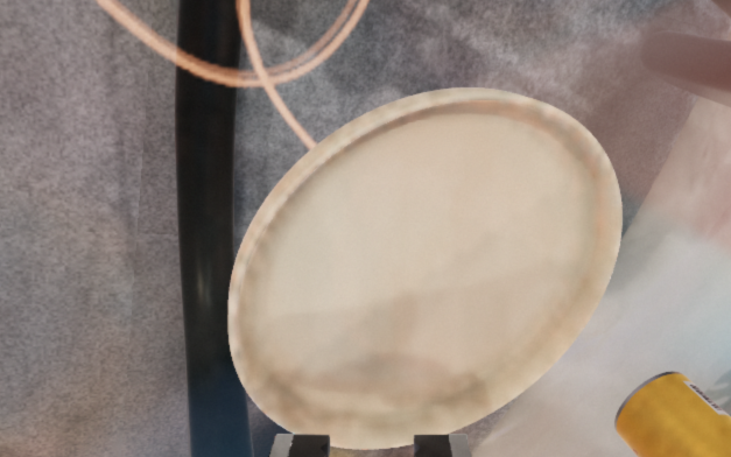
depth at the surface at (323, 223) ... 24.6 cm
depth at the surface at (322, 337) ... 27.7 cm
depth at the cream plate located at (414, 322) ... 29.1 cm
depth at the surface at (637, 445) ... 38.9 cm
depth at the surface at (535, 157) ... 26.5 cm
